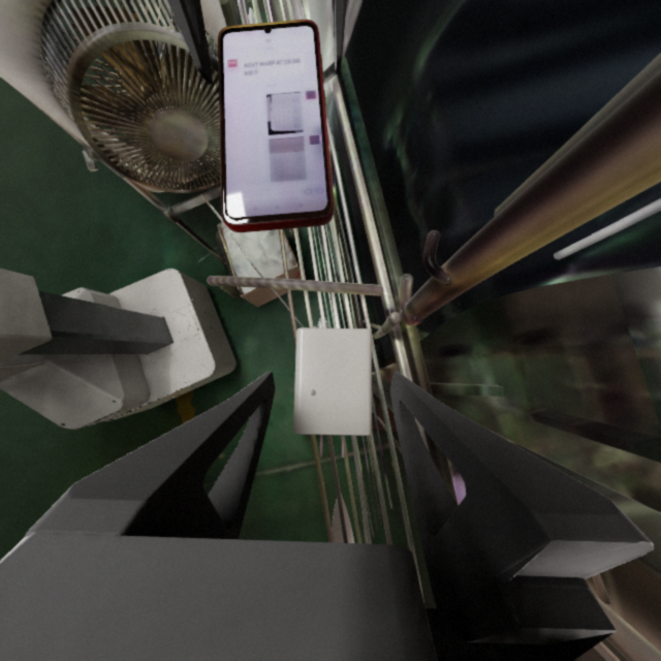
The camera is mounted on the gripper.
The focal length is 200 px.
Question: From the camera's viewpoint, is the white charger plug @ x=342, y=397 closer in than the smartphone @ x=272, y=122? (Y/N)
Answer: Y

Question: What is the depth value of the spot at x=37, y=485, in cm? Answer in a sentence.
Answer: Judging by eye, the spot at x=37, y=485 is 100.1 cm from the camera.

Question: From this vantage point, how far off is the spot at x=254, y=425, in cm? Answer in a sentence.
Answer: The distance from the camera to the spot at x=254, y=425 is 9.8 cm.

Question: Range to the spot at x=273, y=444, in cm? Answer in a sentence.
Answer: From where the picture was taken, the spot at x=273, y=444 is about 101.9 cm away.

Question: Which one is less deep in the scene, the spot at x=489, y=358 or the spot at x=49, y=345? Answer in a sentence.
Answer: The nearer to the camera, of the spot at x=489, y=358 and the spot at x=49, y=345, is the spot at x=49, y=345.

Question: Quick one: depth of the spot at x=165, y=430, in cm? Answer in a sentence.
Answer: From the lens, the spot at x=165, y=430 is about 102.8 cm away.

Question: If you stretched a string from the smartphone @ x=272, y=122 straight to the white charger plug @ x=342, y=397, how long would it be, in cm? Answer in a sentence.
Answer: Between the smartphone @ x=272, y=122 and the white charger plug @ x=342, y=397, the distance is 19.8 cm.

